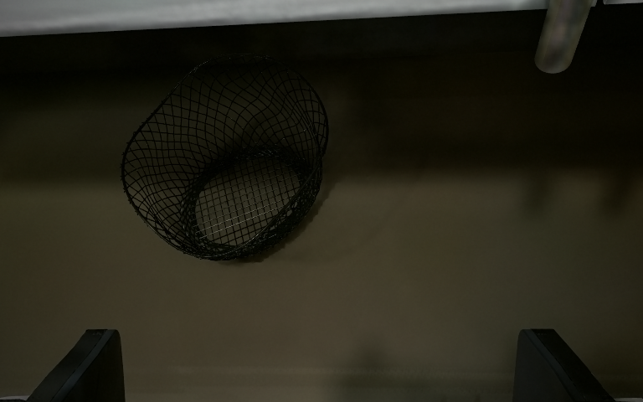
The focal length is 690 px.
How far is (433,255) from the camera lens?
67.4 centimetres

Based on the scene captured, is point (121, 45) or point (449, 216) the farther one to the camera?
point (121, 45)

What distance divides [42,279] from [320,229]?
0.961ft

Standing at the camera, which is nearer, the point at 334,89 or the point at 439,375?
the point at 439,375

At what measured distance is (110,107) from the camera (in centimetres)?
79.3

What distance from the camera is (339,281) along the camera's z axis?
0.676 m

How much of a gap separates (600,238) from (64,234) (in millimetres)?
545

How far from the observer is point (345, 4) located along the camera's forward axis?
249 millimetres

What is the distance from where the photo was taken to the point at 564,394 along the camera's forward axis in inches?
4.71

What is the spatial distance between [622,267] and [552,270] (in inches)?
2.52

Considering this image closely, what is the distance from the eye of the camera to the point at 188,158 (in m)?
0.753

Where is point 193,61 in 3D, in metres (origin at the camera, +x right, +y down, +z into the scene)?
(-0.147, -0.161, 0.796)

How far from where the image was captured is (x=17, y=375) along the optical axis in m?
0.677

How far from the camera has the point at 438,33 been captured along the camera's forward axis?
0.740 metres

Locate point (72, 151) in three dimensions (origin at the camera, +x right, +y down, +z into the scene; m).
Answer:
(-0.279, -0.056, 0.775)

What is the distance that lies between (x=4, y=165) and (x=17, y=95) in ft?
0.302

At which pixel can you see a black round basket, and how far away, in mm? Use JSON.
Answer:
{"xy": [292, 201], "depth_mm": 599}

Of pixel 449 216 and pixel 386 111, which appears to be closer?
pixel 449 216
